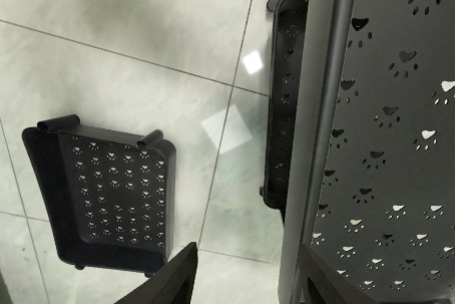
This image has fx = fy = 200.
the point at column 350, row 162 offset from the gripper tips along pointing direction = 126 millimetres
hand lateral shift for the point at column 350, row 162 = 113 millimetres right
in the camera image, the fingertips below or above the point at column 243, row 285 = above
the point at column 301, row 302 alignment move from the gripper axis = 84 millimetres right, 247 millimetres down
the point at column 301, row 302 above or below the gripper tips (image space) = below
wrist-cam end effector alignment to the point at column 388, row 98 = 135 millimetres right, 69 millimetres up
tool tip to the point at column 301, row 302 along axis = 136 millimetres
